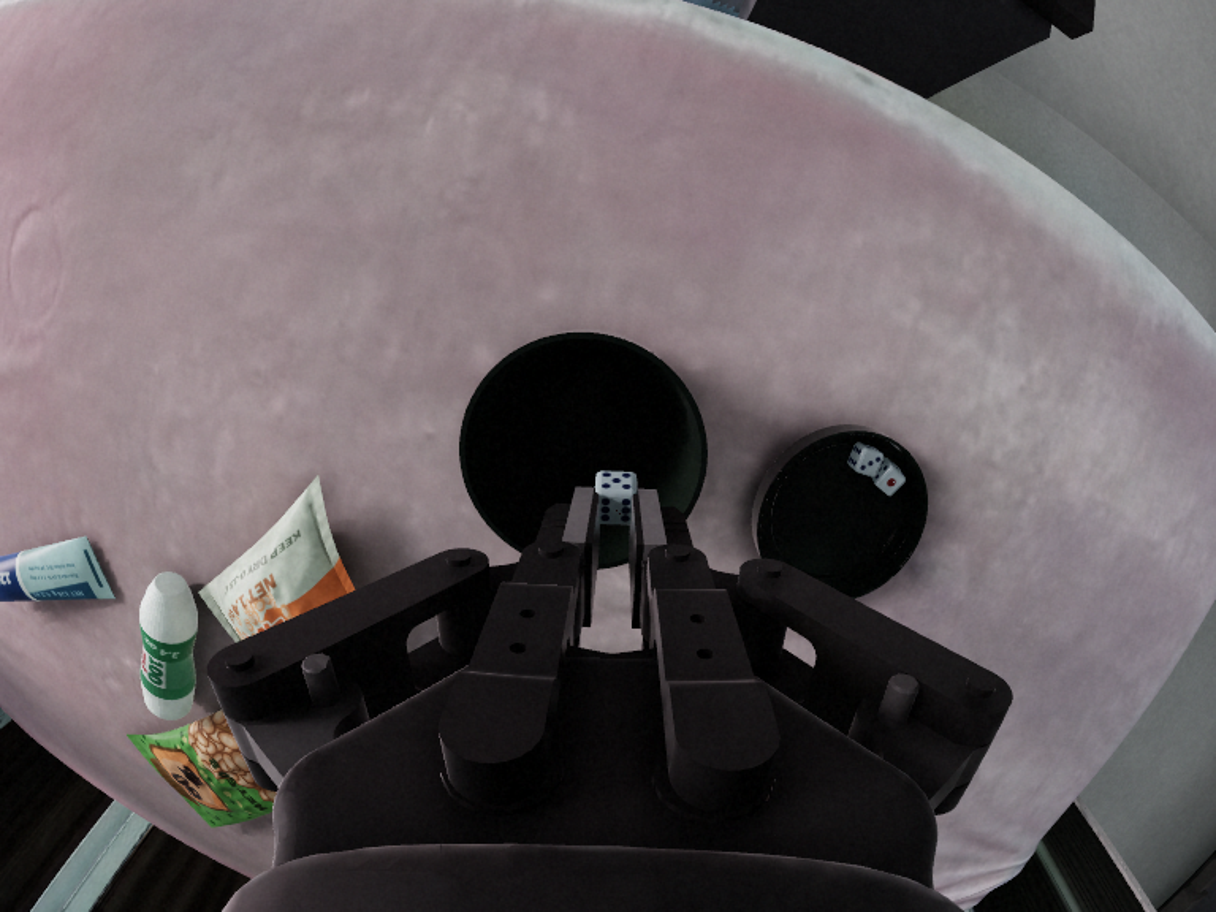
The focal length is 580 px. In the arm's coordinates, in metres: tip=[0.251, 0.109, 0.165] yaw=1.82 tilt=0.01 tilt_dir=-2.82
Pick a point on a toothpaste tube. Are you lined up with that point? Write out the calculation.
Toothpaste tube: pixel (45, 580)
Where the gripper would land: (618, 440)
Gap right in the image ≈ -0.404 m
Gap up in the image ≈ -0.108 m
Image right, in the arm's axes = (cos(yaw), sin(yaw)) = (cos(1.82), sin(1.82)) = (-0.247, 0.969)
Image up, in the arm's axes = (-sin(yaw), cos(yaw)) = (-0.969, -0.247)
Move = gap right × image right + gap up × image up = -0.404 × (-0.247, 0.969) + (-0.108) × (-0.969, -0.247) = (0.204, -0.365) m
Target = tip + move = (0.251, 0.109) + (0.204, -0.365) = (0.455, -0.256) m
Distance to move = √(0.204² + (-0.365)²) = 0.418 m
Lined up (within 0.02 m)? 0.418 ≥ 0.02, so no
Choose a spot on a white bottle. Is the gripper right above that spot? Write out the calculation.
White bottle: pixel (170, 645)
Where the gripper would land: (618, 440)
Gap right in the image ≈ -0.252 m
Gap up in the image ≈ -0.119 m
Image right, in the arm's axes = (cos(yaw), sin(yaw)) = (cos(1.82), sin(1.82)) = (-0.247, 0.969)
Image up, in the arm's axes = (-sin(yaw), cos(yaw)) = (-0.969, -0.247)
Move = gap right × image right + gap up × image up = -0.252 × (-0.247, 0.969) + (-0.119) × (-0.969, -0.247) = (0.178, -0.215) m
Target = tip + move = (0.251, 0.109) + (0.178, -0.215) = (0.429, -0.106) m
Distance to move = √(0.178² + (-0.215)²) = 0.279 m
Lined up (within 0.02 m)? 0.279 ≥ 0.02, so no
